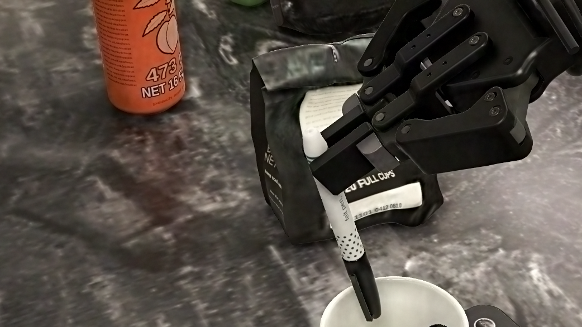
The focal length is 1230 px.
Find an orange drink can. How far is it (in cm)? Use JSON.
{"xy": [143, 35], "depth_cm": 98.8}
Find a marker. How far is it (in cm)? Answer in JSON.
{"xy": [332, 208], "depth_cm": 62.1}
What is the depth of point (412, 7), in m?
0.618
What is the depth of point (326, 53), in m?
0.862
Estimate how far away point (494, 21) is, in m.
0.580
